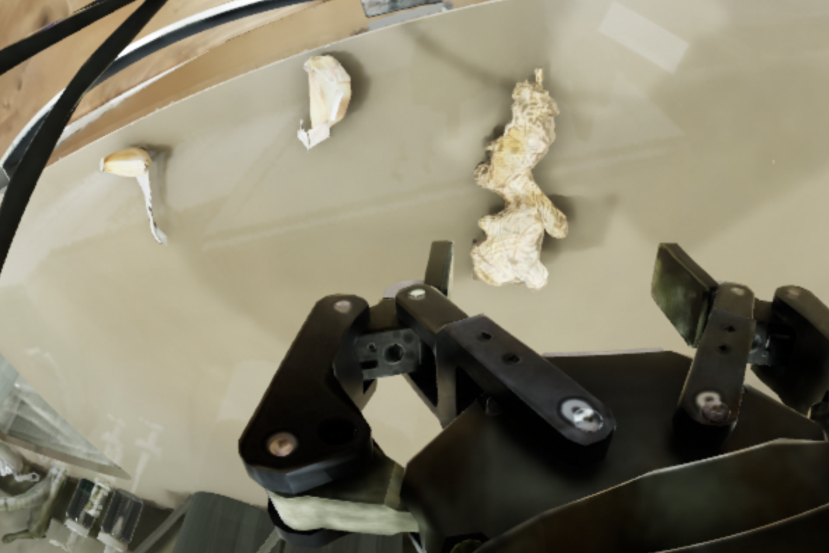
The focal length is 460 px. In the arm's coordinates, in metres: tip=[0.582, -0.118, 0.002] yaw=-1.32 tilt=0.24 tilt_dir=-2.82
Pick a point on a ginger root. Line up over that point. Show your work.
Ginger root: pixel (505, 230)
Spot straight below the gripper: (538, 193)
Error right in the image ≈ -0.015 m
Error up in the image ≈ -0.016 m
Image right, in the arm's axes = (cos(yaw), sin(yaw)) = (cos(-1.32), sin(-1.32)) = (0.248, -0.969)
Image up, in the arm's axes = (-sin(yaw), cos(yaw)) = (0.969, 0.248)
Move = error right * image right + error up * image up = -0.015 * (0.248, -0.969) + (-0.016) * (0.969, 0.248) = (-0.019, 0.011) m
New position = tip + move = (0.582, -0.118) + (-0.019, 0.011) = (0.563, -0.107) m
Distance to move = sqrt((-0.019)^2 + 0.011^2) = 0.022 m
Lined up before the move (within 0.02 m)? 0.022 >= 0.02, so no
